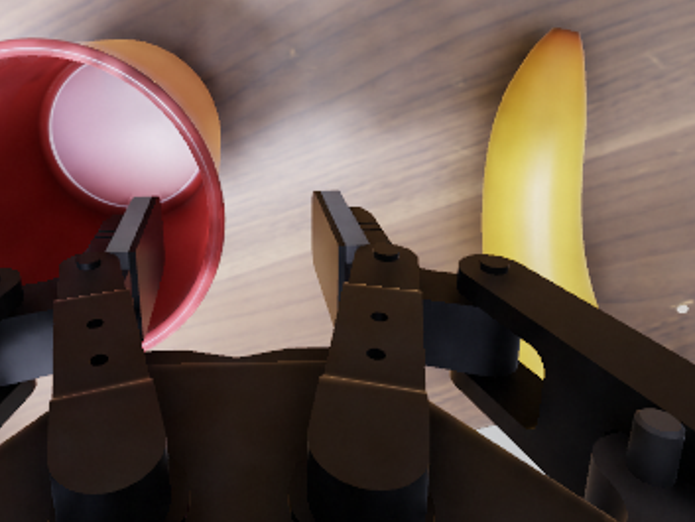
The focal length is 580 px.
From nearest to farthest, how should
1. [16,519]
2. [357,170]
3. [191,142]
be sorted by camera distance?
1. [16,519]
2. [191,142]
3. [357,170]

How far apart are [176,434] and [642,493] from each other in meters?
0.06

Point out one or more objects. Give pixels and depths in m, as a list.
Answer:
- yellow banana (540, 111): 0.201 m

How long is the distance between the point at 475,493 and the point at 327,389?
18 millimetres

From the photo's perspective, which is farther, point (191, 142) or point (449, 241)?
point (449, 241)

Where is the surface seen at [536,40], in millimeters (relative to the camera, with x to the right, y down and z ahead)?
(66, -82, 217)

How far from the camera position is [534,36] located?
0.709 feet

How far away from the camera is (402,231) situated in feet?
0.81

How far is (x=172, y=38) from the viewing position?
0.648 feet

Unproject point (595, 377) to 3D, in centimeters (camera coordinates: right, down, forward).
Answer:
(3.2, 1.4, 9.4)

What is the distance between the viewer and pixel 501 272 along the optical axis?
0.11m

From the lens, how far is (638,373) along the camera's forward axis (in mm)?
92

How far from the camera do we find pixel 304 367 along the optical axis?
0.288 feet

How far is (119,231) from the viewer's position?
0.408 feet

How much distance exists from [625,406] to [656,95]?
0.588ft

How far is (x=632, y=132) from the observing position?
23.8 cm

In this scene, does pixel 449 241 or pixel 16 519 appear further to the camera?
pixel 449 241

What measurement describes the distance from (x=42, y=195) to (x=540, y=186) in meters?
0.18
